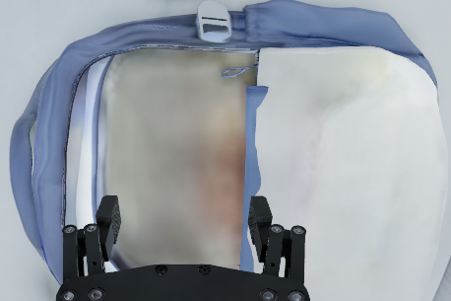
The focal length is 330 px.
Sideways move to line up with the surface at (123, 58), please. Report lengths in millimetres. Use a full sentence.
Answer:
Lining my fingers up with the surface at (123, 58) takes a sideways move of 68 mm left.
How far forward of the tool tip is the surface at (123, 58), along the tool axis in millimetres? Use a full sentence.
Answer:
The fingertips would come level with the surface at (123, 58) after a forward move of 210 mm.
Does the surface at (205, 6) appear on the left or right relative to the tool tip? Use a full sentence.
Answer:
With the gripper as reference, the surface at (205, 6) sits to the right.
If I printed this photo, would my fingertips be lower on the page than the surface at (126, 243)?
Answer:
No.
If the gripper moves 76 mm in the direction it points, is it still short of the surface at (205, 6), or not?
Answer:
Yes.
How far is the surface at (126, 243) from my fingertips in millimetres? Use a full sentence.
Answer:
Measured at the fingertips, my distance to the surface at (126, 243) is 229 mm.
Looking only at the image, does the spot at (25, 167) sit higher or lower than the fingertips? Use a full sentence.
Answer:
The spot at (25, 167) is higher in the image.
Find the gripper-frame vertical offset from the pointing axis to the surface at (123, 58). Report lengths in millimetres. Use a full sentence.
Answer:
From the hand camera's perspective, the surface at (123, 58) is offset from the gripper centerline by 39 mm up.
